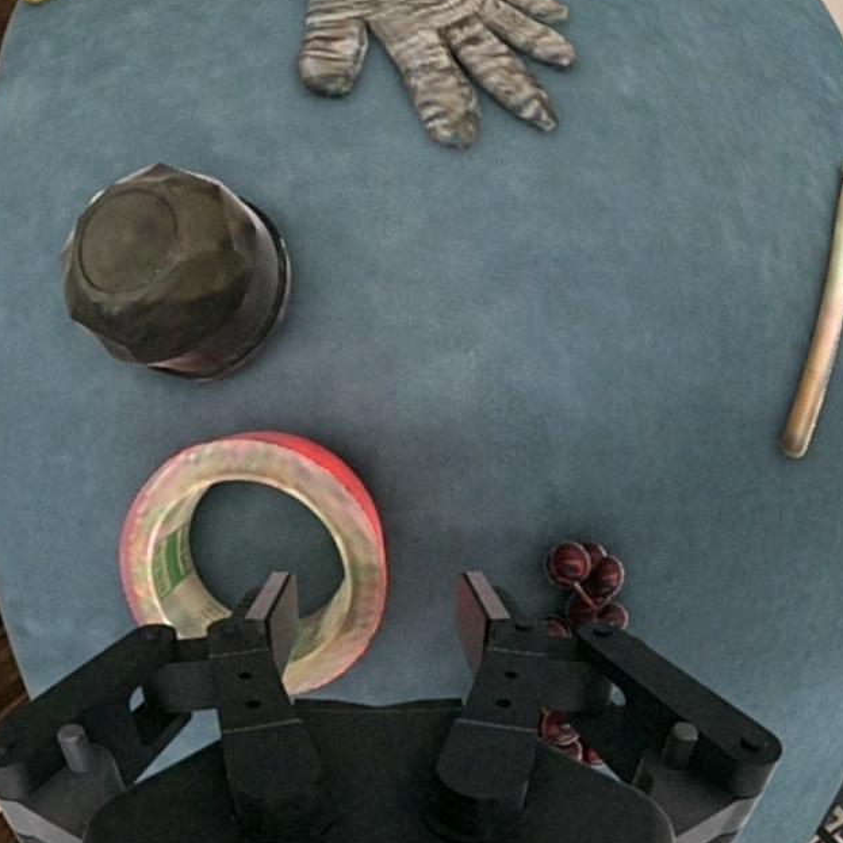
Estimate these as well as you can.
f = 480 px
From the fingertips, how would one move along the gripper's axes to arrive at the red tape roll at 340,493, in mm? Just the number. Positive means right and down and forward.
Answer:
-13, -32, 22
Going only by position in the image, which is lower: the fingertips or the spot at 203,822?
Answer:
the spot at 203,822
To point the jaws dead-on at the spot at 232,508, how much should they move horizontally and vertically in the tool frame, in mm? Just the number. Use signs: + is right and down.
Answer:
-64, -17
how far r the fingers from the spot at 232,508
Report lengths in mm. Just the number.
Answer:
91
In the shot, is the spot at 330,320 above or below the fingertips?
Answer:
above
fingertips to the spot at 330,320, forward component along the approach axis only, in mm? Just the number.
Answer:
64
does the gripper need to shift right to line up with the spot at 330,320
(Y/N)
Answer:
N
